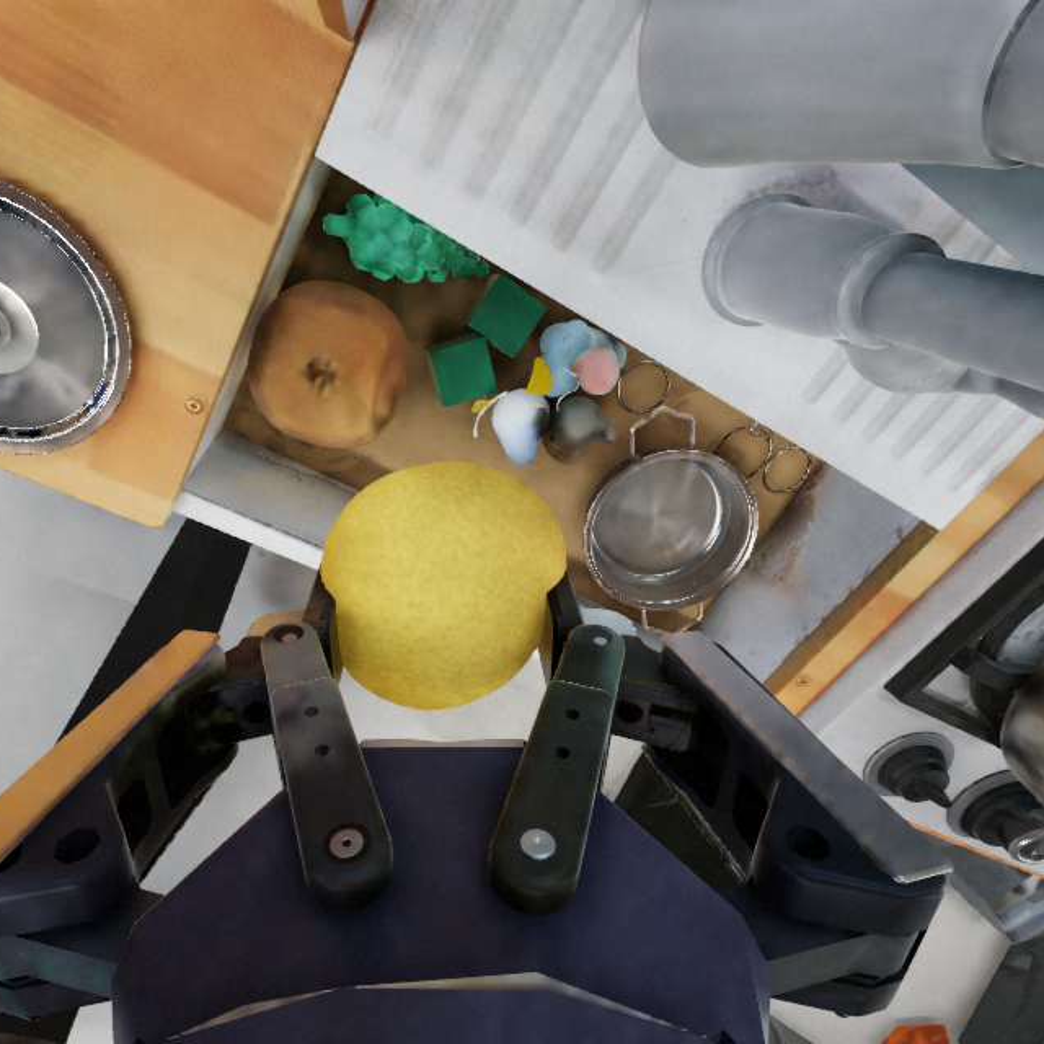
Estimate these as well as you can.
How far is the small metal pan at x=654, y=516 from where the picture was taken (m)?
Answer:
That's 0.400 meters.
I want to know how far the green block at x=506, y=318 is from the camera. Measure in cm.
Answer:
Depth: 32.5 centimeters.
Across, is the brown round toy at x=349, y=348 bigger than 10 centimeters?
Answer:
no
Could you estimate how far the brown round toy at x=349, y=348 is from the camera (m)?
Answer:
Its depth is about 0.291 meters.
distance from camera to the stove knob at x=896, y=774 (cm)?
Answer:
Roughly 35.8 centimeters.
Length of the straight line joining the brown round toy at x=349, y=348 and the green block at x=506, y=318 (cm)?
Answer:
It comes to 8.4 centimeters.
